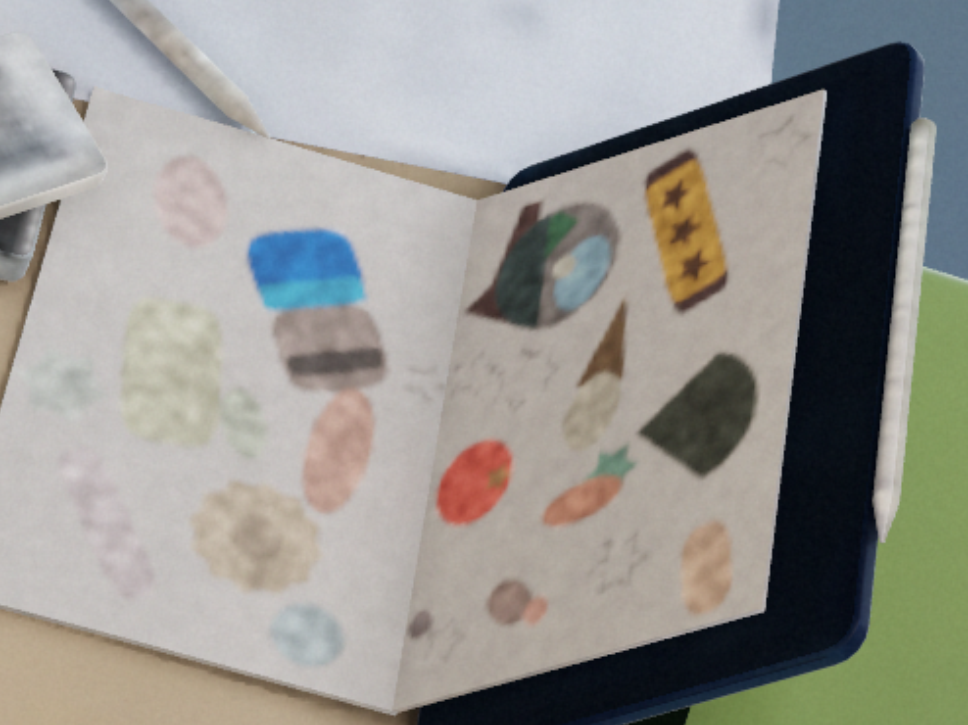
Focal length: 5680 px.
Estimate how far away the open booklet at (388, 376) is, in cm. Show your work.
True span ≈ 27.4 cm
Edge pixels: (21, 332), (787, 424)
Span in pixels = √((787 - 21)² + (424 - 332)²) = 772 px
Depth = focal length × true span / span in pixels = 5680 × 27.4 / 772 = 201.6 cm
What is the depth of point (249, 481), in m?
1.956
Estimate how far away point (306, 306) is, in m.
2.007
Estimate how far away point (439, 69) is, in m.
2.094
